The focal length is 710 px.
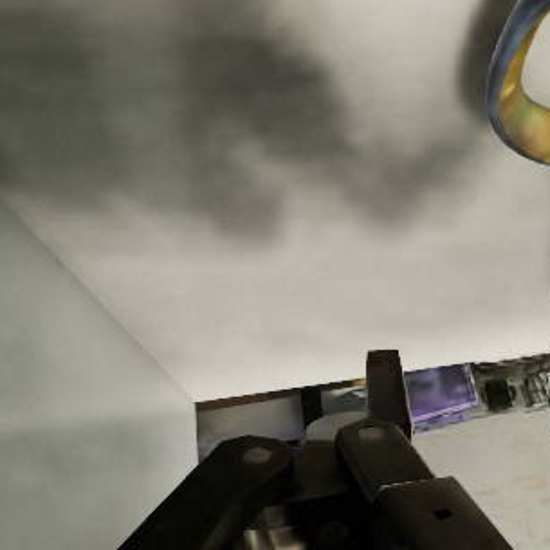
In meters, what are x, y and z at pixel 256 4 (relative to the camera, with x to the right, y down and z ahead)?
(-0.003, -0.053, 0.137)

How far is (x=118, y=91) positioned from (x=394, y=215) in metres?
0.097

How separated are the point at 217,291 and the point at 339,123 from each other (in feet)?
0.340

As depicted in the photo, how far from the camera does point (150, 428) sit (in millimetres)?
302

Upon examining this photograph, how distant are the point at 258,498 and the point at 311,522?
12mm

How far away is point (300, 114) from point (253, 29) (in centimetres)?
3.0

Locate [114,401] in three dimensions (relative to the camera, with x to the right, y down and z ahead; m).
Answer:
(-0.055, 0.044, 0.261)

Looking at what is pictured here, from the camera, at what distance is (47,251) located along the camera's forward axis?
21.9 centimetres

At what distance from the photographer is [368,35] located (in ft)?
0.480

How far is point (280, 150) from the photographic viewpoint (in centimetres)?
18.3

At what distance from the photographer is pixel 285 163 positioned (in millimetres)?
188

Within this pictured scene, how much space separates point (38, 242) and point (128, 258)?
0.092ft

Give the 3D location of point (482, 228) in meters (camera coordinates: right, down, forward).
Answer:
(0.070, -0.016, 0.233)

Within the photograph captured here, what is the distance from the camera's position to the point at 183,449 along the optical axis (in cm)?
35.2

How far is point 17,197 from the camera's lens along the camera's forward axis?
7.60 inches

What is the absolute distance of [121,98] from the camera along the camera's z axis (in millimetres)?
160

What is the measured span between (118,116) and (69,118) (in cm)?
1.0

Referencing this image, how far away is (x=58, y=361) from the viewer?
8.53 inches
